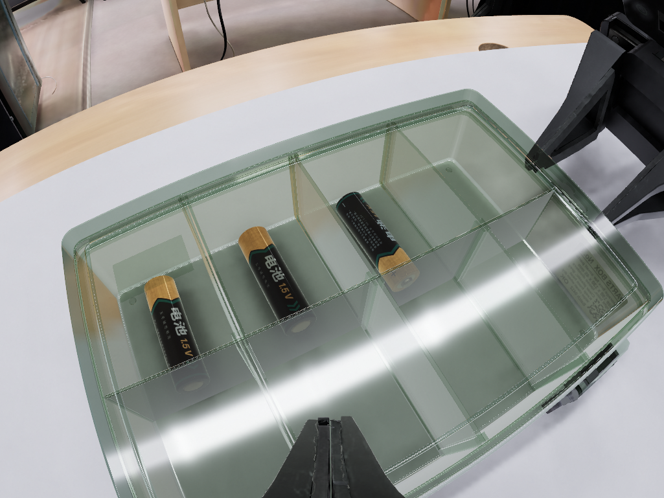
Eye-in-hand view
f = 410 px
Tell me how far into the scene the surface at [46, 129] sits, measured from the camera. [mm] 277 millimeters, roughly.
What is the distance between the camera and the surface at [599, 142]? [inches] Estimated at 9.8 inches.
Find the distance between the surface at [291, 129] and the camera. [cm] It's about 23.6 centimeters away.
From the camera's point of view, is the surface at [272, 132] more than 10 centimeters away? yes
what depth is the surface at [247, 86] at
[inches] Approximately 11.7 inches.
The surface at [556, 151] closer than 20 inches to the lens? yes
